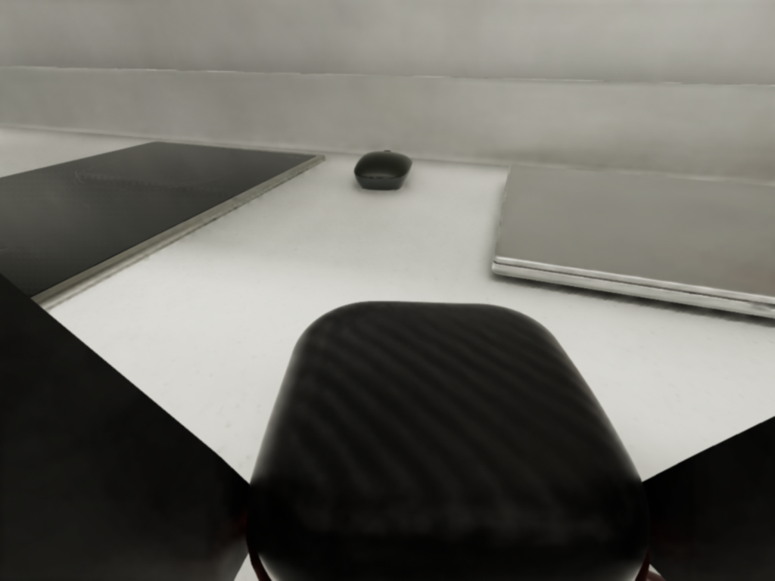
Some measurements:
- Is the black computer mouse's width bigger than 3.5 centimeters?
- Yes.
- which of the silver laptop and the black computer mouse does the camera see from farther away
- The black computer mouse.
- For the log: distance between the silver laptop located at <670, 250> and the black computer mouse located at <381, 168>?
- 26.0 centimeters.
